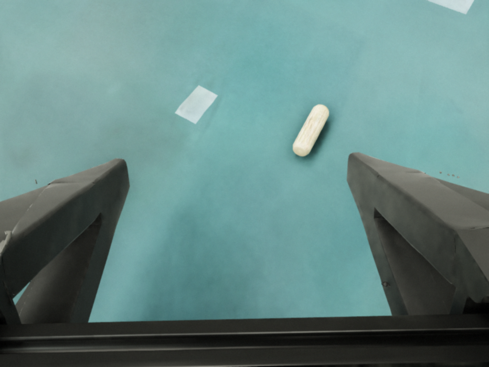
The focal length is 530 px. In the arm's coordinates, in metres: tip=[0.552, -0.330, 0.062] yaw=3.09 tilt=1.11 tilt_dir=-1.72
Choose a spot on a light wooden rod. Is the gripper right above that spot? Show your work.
Light wooden rod: pixel (310, 124)
Where the gripper would land: (215, 214)
Gap right in the picture ≈ 0.039 m
Gap up in the picture ≈ 0.039 m
Picture right, in the arm's axes = (cos(yaw), sin(yaw)) = (cos(3.09), sin(3.09)) = (-0.999, 0.052)
Picture up, in the arm's axes = (-sin(yaw), cos(yaw)) = (-0.052, -0.999)
Move = gap right × picture right + gap up × picture up = 0.039 × (-0.999, 0.052) + 0.039 × (-0.052, -0.999) = (-0.041, -0.037) m
Target = tip + move = (0.552, -0.330) + (-0.041, -0.037) = (0.511, -0.367) m
Distance to move = √((-0.041)² + (-0.037)²) = 0.055 m
Lined up (within 0.02 m)? 0.055 ≥ 0.02, so no
